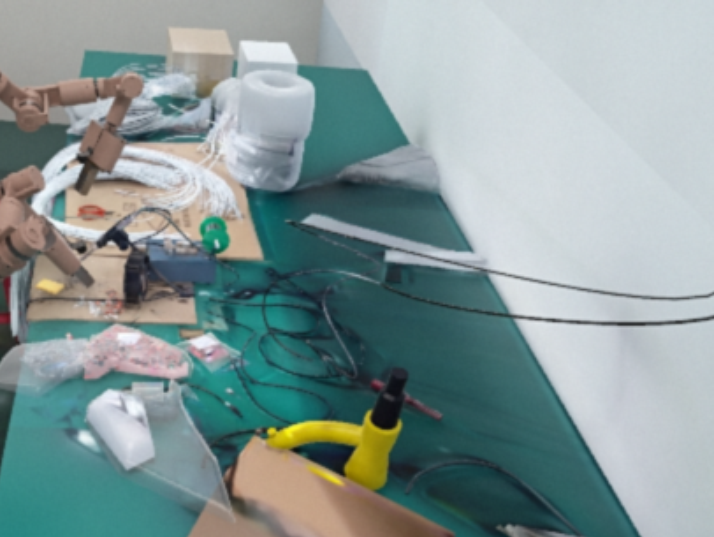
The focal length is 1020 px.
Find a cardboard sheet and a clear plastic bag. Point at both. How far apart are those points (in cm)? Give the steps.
Cardboard sheet: at (308, 534), depth: about 188.0 cm
Clear plastic bag: at (150, 460), depth: about 198.0 cm
Gap in the image plane: about 32.6 cm
Depth gap = 198.0 - 188.0 = 10.0 cm
Total distance = sqrt(gap in the image plane^2 + depth gap^2) = sqrt(32.6^2 + 10.0^2) = 34.1 cm
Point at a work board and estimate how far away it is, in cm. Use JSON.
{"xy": [159, 308], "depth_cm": 251.0}
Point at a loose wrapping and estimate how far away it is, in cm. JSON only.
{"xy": [407, 175], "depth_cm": 323.8}
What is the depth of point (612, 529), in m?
2.008
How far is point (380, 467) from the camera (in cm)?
201.3
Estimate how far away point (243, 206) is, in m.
3.003
